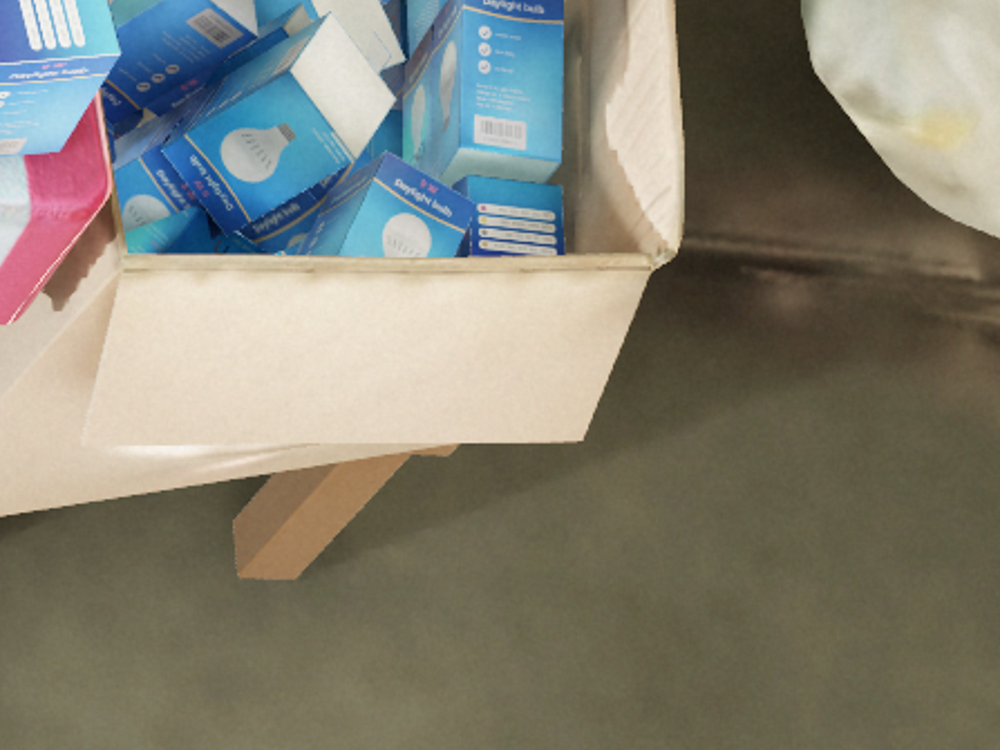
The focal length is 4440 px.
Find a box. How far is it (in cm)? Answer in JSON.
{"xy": [289, 126], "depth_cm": 256.1}
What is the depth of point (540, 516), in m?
3.20
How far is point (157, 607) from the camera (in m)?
3.06
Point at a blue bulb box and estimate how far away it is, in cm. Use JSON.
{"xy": [30, 48], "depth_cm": 215.3}
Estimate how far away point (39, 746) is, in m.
2.99
